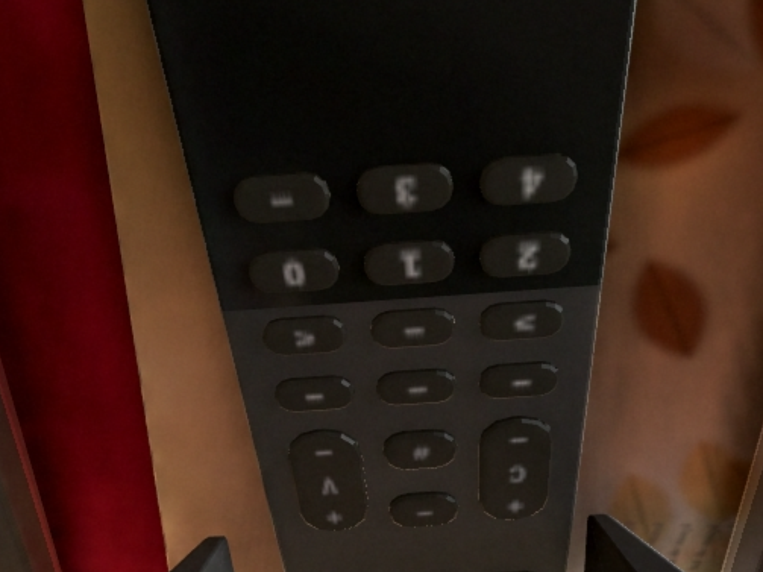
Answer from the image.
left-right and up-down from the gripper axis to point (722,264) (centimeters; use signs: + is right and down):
4, -5
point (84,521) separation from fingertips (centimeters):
7
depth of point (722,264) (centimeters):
9
